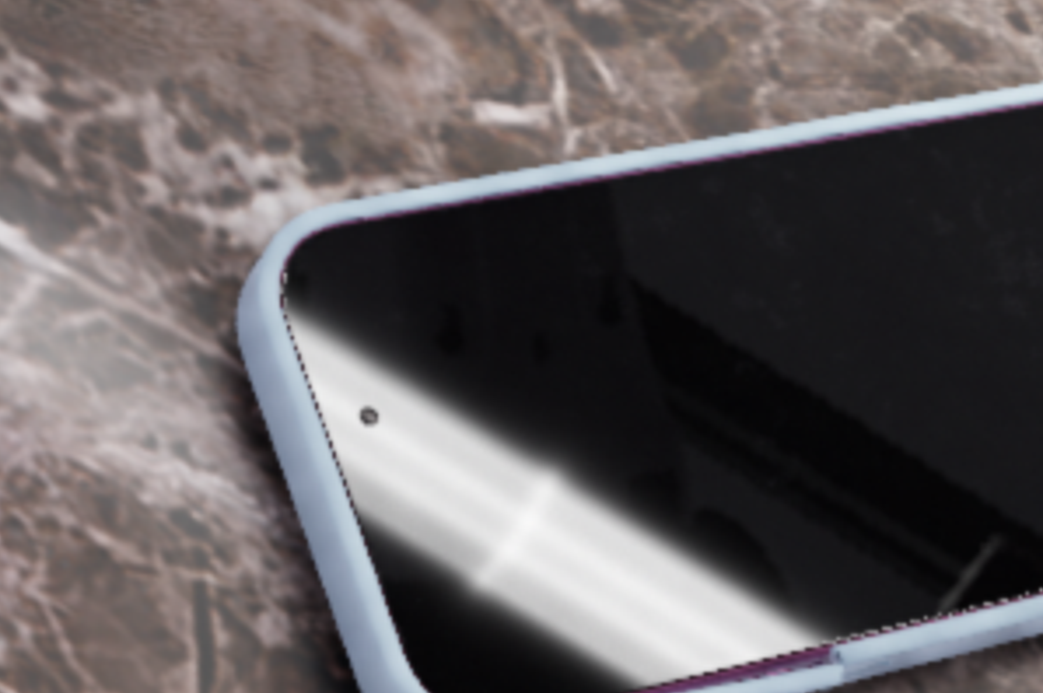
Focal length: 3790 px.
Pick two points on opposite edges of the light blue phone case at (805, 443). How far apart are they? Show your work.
True size ≈ 7.8 cm
Opposite edges: (732, 136), (861, 678)
Size in pixels = √((861 - 732)² + (678 - 136)²) = 557 px
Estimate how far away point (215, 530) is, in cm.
47.7
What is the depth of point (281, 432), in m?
0.479
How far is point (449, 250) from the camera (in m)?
0.492
